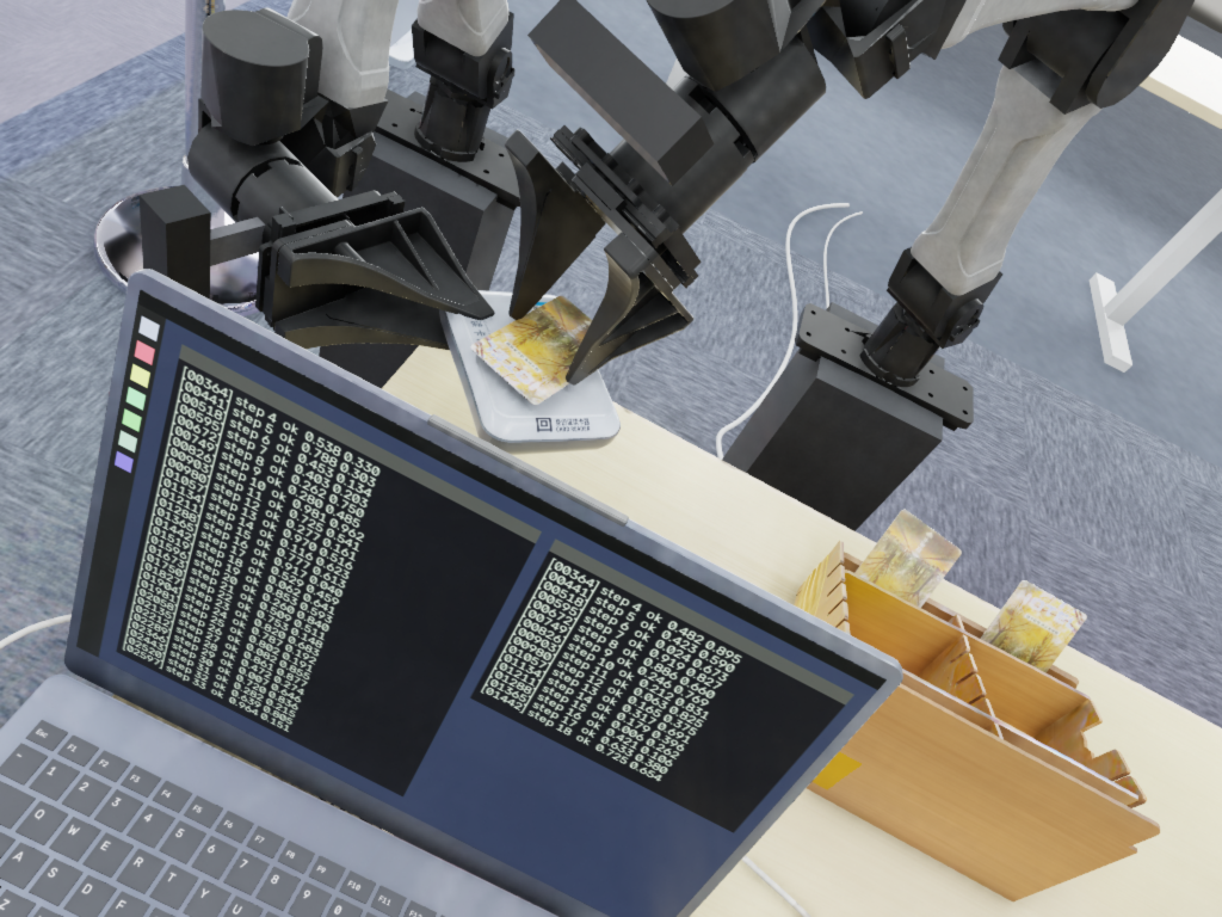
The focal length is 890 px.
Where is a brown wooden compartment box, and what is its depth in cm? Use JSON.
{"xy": [973, 739], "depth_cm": 50.2}
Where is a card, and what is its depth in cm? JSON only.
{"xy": [531, 343], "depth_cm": 53.2}
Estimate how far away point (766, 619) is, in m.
0.36
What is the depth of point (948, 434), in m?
2.21
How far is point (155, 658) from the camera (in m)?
0.45
